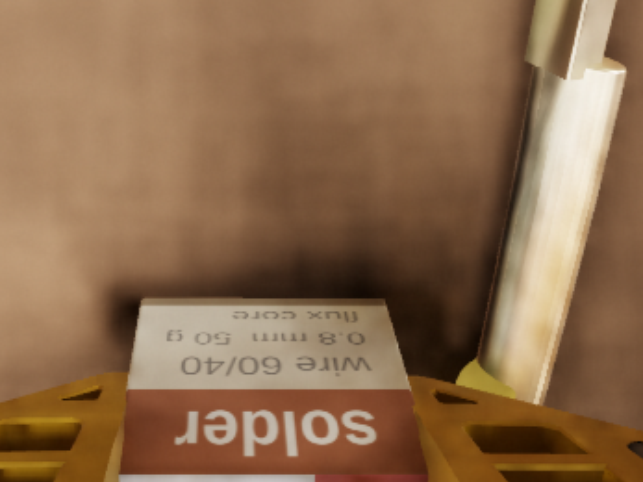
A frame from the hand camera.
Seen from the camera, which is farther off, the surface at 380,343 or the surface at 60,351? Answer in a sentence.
When the surface at 380,343 and the surface at 60,351 are compared by camera distance, the farther is the surface at 60,351.
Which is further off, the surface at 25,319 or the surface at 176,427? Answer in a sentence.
Of the pair the surface at 25,319 and the surface at 176,427, the one farther out is the surface at 25,319.
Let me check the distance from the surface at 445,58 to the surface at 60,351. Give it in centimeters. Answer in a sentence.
From the surface at 445,58 to the surface at 60,351 it is 7.8 cm.
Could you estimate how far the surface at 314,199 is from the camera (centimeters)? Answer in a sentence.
Relative to the camera, the surface at 314,199 sits at a depth of 12.5 cm.
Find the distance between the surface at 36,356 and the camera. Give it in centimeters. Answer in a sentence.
From the lens, the surface at 36,356 is about 13.5 cm away.
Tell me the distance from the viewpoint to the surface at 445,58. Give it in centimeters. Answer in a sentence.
The estimated depth of the surface at 445,58 from the camera is 11.6 cm.
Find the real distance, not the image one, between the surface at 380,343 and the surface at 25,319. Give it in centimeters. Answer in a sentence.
The estimated distance from the surface at 25,319 to the surface at 380,343 is 6.1 cm.
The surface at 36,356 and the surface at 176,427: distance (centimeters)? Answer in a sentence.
The 3D distance between the surface at 36,356 and the surface at 176,427 comes to 5.2 cm.
